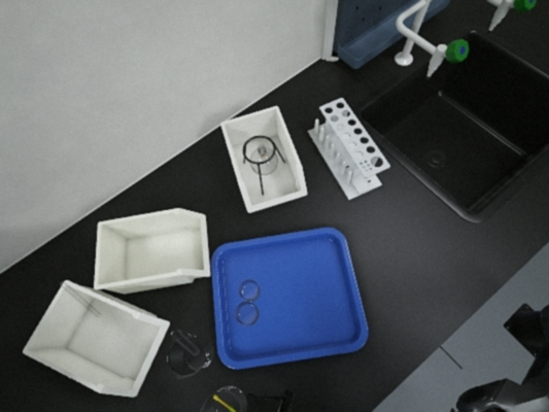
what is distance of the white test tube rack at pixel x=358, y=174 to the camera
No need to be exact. 86 centimeters
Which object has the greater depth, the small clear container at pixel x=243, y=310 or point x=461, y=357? point x=461, y=357
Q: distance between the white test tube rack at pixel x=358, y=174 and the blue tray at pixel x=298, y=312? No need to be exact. 39 centimeters
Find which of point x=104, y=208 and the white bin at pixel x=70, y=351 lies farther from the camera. point x=104, y=208
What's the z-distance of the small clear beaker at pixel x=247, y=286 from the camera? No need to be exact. 77 centimeters
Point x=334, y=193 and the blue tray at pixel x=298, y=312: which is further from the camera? point x=334, y=193
